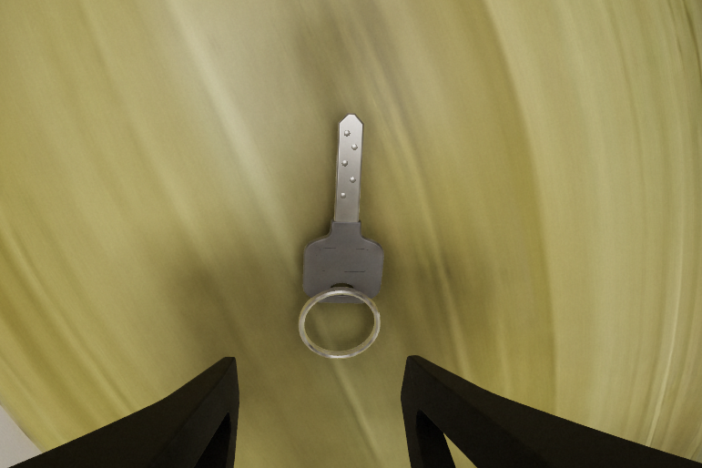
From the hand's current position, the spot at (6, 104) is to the left.
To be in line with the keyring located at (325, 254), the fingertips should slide 0.3 cm right.
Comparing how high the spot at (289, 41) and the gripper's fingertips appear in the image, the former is higher.
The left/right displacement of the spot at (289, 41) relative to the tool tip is 0.9 cm left.
